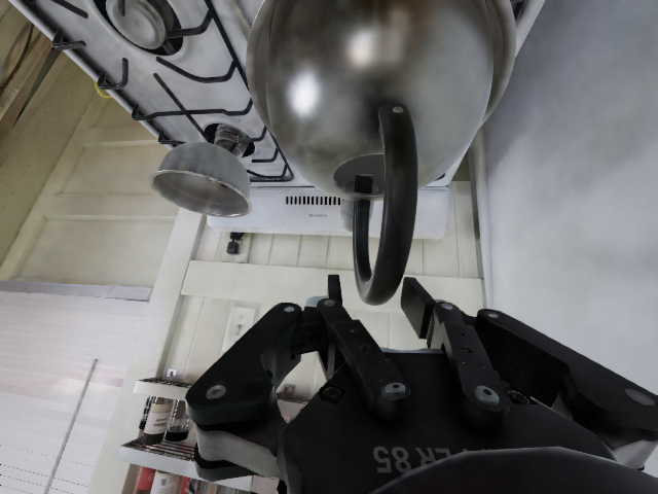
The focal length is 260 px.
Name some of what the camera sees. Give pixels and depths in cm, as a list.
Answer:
- silver kettle (386, 104): 15.3 cm
- glass container (176, 433): 53.2 cm
- silver bowl (176, 177): 51.3 cm
- spice bottle (153, 419): 54.7 cm

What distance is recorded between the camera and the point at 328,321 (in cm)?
10.7

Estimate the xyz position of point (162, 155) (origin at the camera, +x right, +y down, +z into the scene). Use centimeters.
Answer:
(-71.8, -39.4, 110.8)

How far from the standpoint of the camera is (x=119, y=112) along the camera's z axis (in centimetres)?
126.0

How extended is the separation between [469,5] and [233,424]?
236 mm

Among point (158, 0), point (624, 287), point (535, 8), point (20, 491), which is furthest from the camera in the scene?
point (20, 491)

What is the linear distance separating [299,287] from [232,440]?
59.9 centimetres

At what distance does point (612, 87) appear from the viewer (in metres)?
0.276

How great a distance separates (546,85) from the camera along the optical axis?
1.288 feet

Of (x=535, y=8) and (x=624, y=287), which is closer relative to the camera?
(x=624, y=287)

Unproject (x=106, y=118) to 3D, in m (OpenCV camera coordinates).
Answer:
(-1.095, -0.629, 1.260)

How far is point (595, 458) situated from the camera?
36mm

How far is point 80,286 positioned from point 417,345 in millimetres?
1105

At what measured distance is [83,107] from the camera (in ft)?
4.241

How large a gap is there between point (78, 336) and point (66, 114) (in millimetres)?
1093

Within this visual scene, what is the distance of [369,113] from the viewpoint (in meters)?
0.158

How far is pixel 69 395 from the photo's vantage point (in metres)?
0.764

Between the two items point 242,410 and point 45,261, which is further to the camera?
point 45,261
